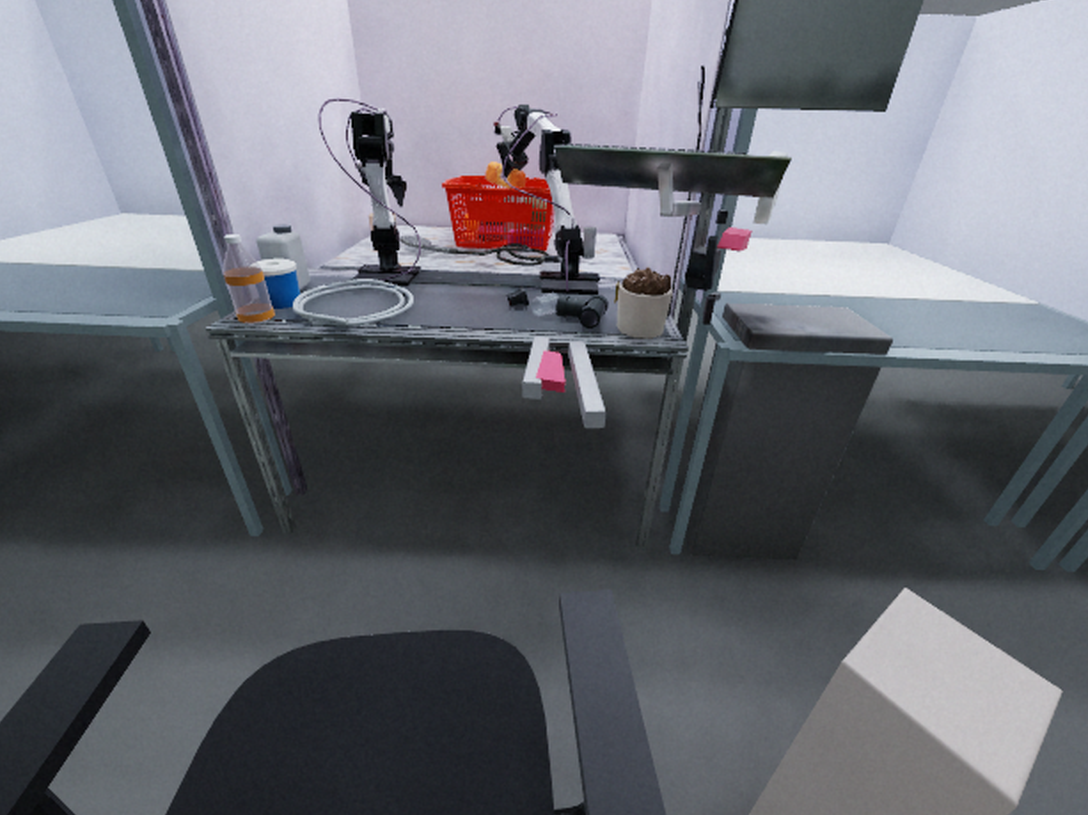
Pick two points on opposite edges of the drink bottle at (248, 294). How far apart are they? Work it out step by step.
True size ≈ 19.5 cm
Edges: (234, 243), (257, 323)
Apparent size = √((257 - 234)² + (323 - 243)²) = 83 px
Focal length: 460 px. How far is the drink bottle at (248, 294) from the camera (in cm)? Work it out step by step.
Distance from the camera = focal length × true size / apparent size = 460 × 19.5 / 83 = 108.1 cm
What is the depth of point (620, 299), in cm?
119.1
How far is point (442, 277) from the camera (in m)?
1.564
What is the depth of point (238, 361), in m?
1.256
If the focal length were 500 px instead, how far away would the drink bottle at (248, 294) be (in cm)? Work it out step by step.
Distance from the camera = focal length × true size / apparent size = 500 × 19.5 / 83 = 117.5 cm
